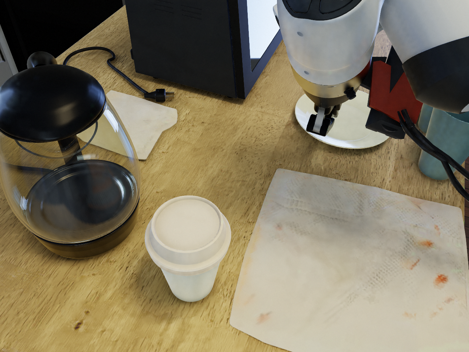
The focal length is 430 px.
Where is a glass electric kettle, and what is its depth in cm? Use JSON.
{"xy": [69, 114], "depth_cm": 41.3}
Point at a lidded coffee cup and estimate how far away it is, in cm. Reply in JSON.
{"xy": [200, 231], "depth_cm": 43.8}
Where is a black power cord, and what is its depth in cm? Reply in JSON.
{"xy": [158, 92], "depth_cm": 77.0}
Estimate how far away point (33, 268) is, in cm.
53.6
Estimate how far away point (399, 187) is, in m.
0.655
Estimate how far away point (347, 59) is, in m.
0.374
